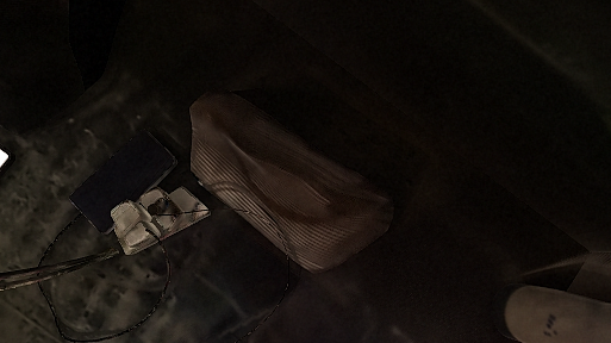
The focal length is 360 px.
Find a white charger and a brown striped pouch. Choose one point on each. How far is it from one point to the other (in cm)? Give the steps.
White charger: at (164, 203), depth ≈ 40.7 cm
Brown striped pouch: at (276, 160), depth ≈ 35.2 cm
Offset in the image plane ≈ 13.1 cm
Depth offset = 40.7 - 35.2 = 5.5 cm
Straight-line distance = sqrt(offset in the image plane^2 + depth offset^2) = sqrt(13.1^2 + 5.5^2) = 14.2 cm
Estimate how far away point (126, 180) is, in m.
0.460
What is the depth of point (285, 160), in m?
0.353
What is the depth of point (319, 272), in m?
0.479
